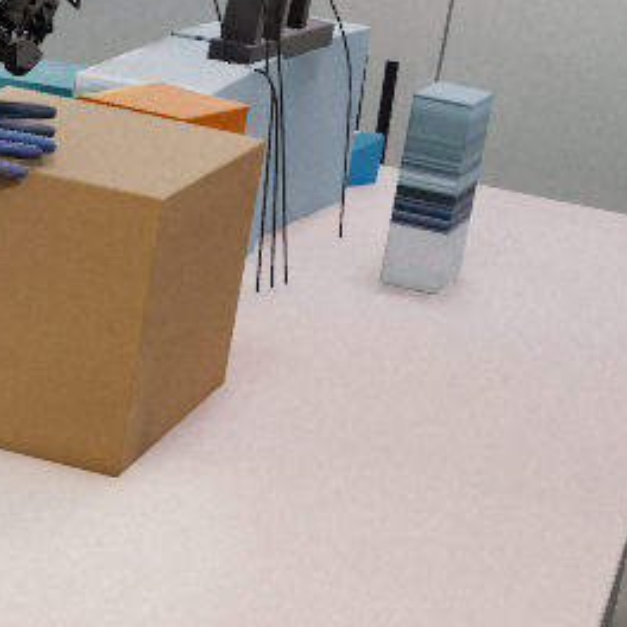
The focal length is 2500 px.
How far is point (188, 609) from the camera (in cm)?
203.7
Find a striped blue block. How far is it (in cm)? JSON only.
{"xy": [445, 143], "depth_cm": 326.3}
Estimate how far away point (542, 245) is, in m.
3.743
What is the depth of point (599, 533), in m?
2.402
